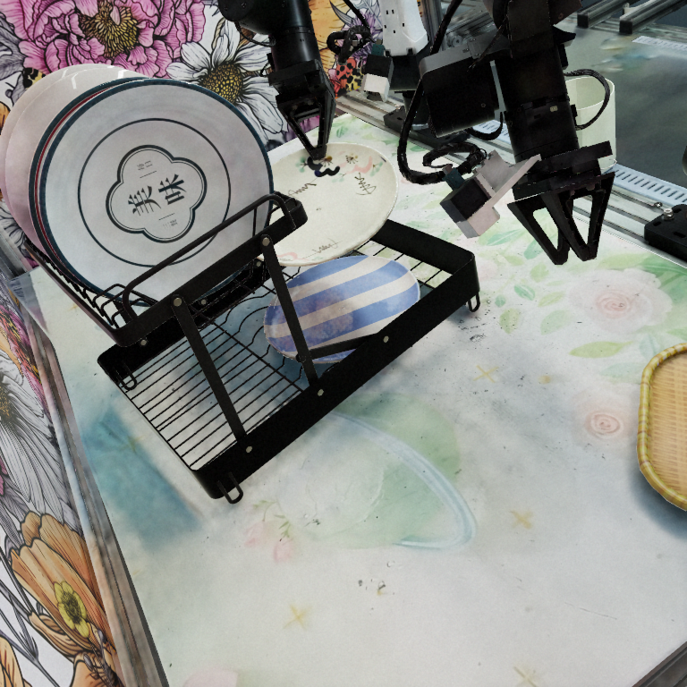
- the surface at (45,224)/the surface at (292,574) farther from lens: The surface at (292,574).
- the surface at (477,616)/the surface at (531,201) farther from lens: The surface at (531,201).
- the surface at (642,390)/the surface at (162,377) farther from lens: The surface at (162,377).
